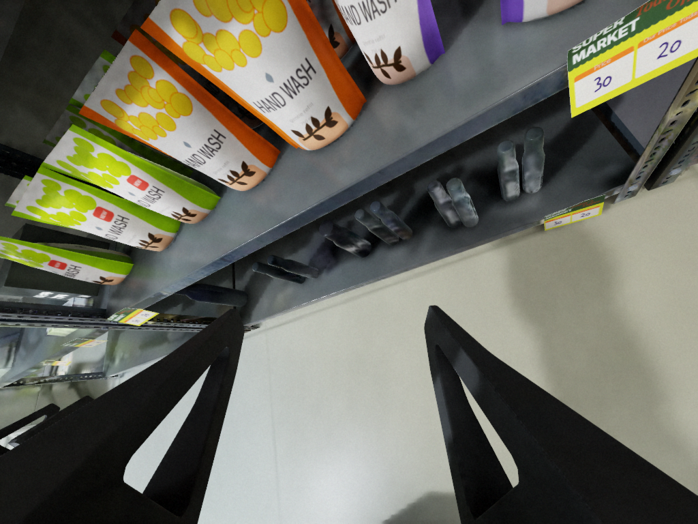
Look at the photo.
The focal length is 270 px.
### Tell me how far into the scene the soap pouch located at [299, 101] sits, measured from the camera. (Unit: cm) Just the number.
33.0

### Can you tell how far the dark cylinder located at [307, 270] is from the camera? (Unit: cm) Just the number.
80.6

### Tell me how far it is between the spot at pixel [621, 188] and the spot at pixel [644, 427]. (Unit: cm) Just the number.
43.3

### The spot at pixel [632, 52] is how far from the camera? (Unit: cm) Just the number.
24.6

### Distance, the soap pouch located at [299, 101] to the dark cylinder located at [307, 270]? (Unit: cm) Just the number.
52.8

### How far back from the lens is the spot at pixel [450, 368]? (Unit: cm) Just the number.
9.9

### The spot at pixel [314, 142] is further than the spot at pixel [129, 432] by how much? (Unit: cm) Just the number.
32.7

